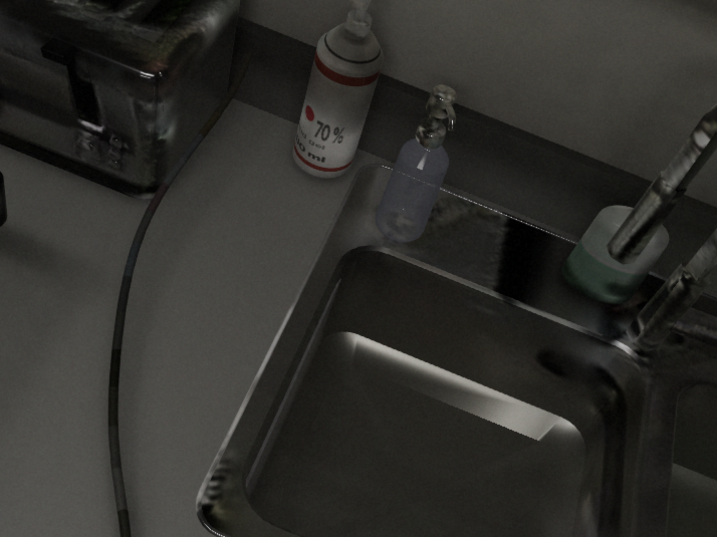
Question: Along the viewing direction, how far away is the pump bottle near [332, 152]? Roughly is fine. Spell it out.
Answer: forty-one inches

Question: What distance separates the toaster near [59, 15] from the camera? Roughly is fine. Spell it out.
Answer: thirty-five inches

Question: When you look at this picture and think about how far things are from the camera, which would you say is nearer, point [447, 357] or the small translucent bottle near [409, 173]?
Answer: the small translucent bottle near [409, 173]

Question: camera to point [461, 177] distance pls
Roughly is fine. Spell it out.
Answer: forty-three inches

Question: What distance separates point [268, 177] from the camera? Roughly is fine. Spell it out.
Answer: forty-two inches

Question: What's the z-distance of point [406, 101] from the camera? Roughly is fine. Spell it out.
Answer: forty-one inches

